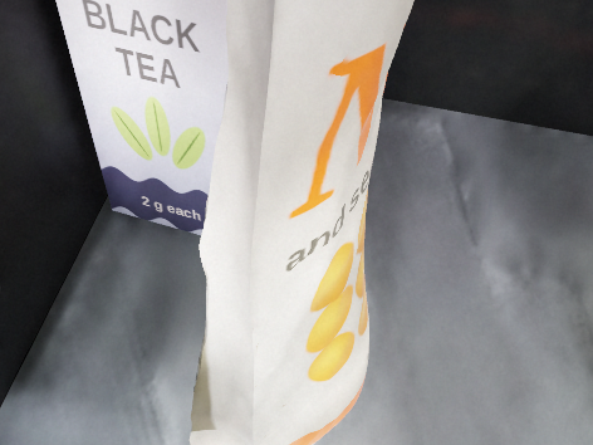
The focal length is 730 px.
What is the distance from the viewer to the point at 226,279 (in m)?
0.175

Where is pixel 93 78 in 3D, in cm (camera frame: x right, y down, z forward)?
(-8.2, -5.7, 29.0)

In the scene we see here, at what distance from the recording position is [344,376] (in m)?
0.248

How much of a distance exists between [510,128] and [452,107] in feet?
0.109

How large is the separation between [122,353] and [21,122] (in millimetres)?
107

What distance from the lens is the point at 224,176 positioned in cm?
14.8

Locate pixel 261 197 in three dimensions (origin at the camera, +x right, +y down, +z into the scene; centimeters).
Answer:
(-0.7, -0.5, 13.8)

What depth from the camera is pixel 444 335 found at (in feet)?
1.063

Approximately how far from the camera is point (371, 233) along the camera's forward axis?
0.357m

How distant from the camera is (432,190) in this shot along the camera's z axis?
0.376 meters

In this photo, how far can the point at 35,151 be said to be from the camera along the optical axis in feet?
0.933

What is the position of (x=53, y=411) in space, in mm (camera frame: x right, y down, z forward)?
(-101, 79, 294)

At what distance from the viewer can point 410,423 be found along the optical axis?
29.8 cm

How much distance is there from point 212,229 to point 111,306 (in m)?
0.181

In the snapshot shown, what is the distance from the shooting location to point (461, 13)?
36.5 cm
